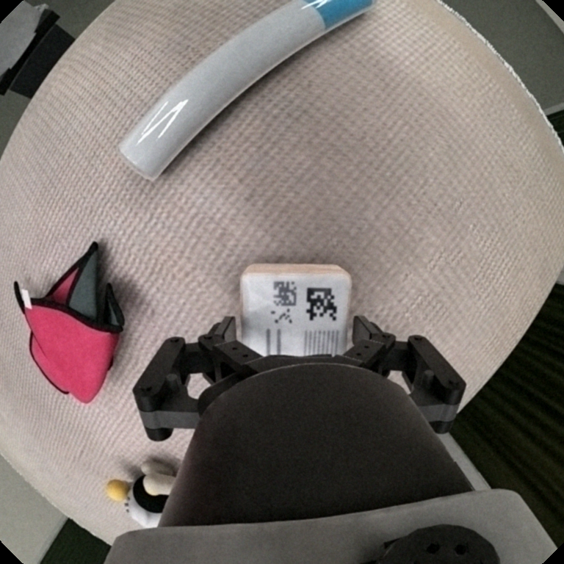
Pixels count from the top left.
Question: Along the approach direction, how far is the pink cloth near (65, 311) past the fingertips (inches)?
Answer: 0.2 inches

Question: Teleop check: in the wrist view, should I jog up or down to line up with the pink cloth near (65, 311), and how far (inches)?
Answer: up: 0.1 inches

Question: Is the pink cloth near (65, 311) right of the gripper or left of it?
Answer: left

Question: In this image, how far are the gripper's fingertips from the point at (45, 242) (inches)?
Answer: 11.8 inches

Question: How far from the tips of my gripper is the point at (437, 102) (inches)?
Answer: 10.2 inches

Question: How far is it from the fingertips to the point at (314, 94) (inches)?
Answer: 7.9 inches

